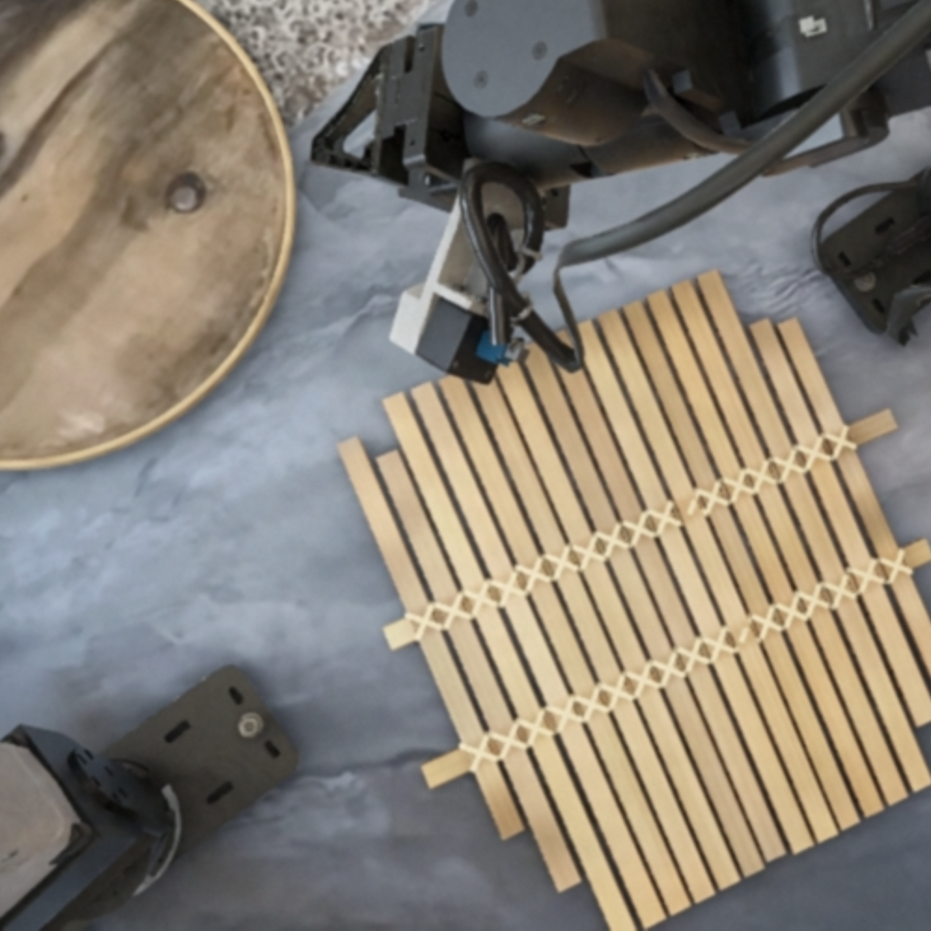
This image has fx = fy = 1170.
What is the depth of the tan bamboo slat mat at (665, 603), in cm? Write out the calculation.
True size ≈ 28.4 cm
Edge pixels: (440, 692), (885, 517)
Apparent size = sqrt((885 - 440)^2 + (692 - 517)^2) = 478 px
Depth = focal length * true size / apparent size = 1170 * 28.4 / 478 = 69.5 cm
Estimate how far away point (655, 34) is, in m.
0.40
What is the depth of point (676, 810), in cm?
65.9
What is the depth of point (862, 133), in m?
0.41
